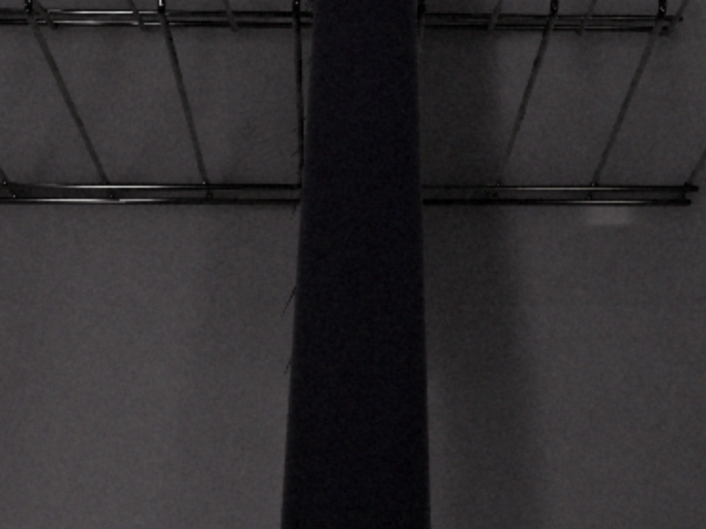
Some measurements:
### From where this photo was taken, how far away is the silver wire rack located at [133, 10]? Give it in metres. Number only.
0.359

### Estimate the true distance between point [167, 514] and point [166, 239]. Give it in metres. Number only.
0.102

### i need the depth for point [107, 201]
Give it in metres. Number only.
0.345

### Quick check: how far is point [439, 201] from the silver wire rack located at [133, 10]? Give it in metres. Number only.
0.145

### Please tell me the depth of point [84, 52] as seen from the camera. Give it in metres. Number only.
0.373

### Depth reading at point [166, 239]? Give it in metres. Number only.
0.343

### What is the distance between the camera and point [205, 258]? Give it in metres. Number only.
0.341

